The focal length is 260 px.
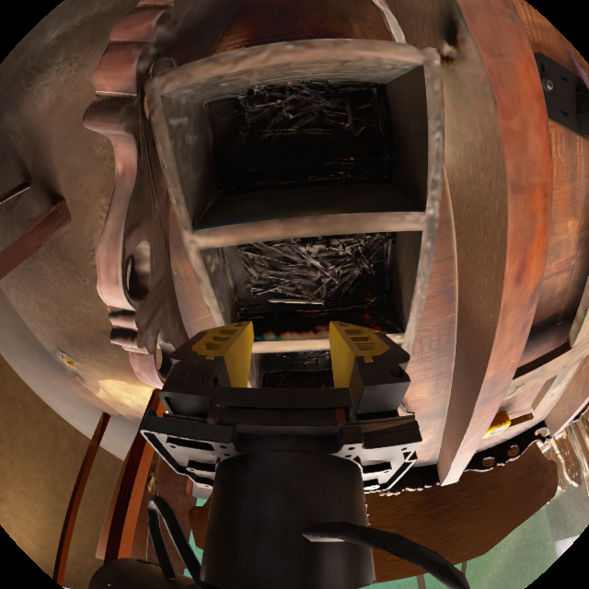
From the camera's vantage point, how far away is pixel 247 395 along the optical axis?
0.08m

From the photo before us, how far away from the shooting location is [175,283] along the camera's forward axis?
275 mm

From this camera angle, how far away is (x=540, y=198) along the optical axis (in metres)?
0.11

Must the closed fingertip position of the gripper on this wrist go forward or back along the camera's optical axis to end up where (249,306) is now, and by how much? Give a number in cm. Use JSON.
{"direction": "forward", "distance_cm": 3.0}

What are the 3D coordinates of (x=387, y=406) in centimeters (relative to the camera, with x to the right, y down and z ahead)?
(4.0, 4.8, 9.9)

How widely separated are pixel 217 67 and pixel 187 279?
22.3 cm

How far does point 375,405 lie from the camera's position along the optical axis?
98 mm

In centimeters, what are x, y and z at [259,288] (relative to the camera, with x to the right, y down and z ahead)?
(-2.6, -0.4, 18.6)

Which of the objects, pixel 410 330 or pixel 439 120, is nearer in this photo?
pixel 439 120

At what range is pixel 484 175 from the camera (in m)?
0.13

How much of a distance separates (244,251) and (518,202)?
192 mm

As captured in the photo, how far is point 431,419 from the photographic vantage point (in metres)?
0.46

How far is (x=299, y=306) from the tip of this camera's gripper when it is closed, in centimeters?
3.6

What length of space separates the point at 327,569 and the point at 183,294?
29.1cm

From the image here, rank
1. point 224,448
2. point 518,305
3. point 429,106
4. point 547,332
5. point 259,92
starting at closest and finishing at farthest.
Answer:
1. point 224,448
2. point 429,106
3. point 259,92
4. point 518,305
5. point 547,332

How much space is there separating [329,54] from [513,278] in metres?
0.20

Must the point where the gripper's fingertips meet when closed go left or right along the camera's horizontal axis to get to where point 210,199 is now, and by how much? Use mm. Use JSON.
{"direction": "left", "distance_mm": 56}

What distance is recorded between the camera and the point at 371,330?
14.0 cm

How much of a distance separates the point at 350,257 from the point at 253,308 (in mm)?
85

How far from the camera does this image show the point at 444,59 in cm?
9.7

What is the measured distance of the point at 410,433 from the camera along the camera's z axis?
7.3cm

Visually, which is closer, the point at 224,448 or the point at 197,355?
the point at 224,448

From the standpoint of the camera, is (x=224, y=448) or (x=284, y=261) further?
(x=284, y=261)

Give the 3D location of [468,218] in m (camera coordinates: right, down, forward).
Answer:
(0.152, -0.066, 0.182)

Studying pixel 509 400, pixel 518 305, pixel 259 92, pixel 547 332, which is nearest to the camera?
pixel 259 92

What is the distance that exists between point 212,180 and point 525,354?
55.1 cm

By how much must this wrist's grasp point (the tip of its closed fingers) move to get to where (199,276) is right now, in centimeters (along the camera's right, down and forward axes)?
(-5.9, -3.4, -1.1)
